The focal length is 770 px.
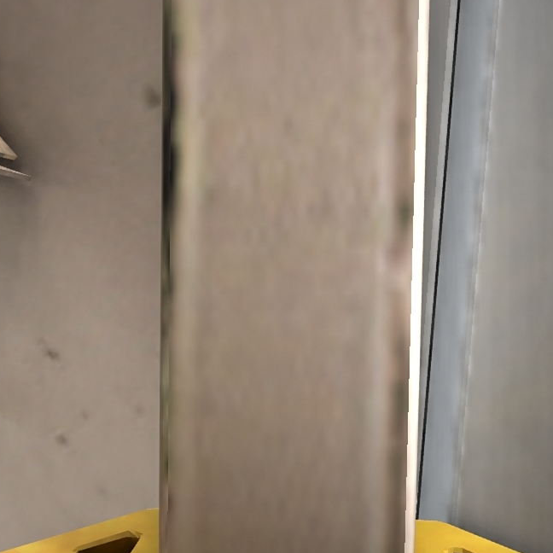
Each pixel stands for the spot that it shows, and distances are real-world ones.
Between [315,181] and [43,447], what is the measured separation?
14.8 cm

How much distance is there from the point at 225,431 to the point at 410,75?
34mm

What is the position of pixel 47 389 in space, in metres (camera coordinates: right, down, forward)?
(-0.056, 0.028, 0.191)

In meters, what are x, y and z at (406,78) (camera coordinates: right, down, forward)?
(0.011, -0.017, 0.065)

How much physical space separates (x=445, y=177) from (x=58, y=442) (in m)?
0.122

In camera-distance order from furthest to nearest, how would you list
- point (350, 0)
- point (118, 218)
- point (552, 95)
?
point (118, 218) > point (552, 95) > point (350, 0)

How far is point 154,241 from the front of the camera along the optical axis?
0.616 ft

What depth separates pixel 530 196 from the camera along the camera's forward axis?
0.094 meters

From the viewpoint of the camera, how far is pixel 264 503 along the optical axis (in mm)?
67

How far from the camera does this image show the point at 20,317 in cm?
19.0

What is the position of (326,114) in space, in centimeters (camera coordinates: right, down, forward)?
(0.4, -1.4, 6.5)

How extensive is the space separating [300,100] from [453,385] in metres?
0.049

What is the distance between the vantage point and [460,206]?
0.103 m

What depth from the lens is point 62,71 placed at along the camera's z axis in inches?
7.37

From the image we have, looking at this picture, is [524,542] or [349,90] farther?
[524,542]

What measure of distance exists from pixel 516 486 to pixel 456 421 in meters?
0.011

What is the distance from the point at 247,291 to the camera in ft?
0.218

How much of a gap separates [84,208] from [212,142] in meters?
0.129

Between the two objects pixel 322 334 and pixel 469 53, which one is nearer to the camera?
pixel 322 334

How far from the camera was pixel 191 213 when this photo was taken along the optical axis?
6.7 cm

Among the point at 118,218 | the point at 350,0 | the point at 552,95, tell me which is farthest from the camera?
the point at 118,218

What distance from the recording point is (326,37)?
0.214 ft

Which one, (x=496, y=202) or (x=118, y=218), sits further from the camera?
(x=118, y=218)
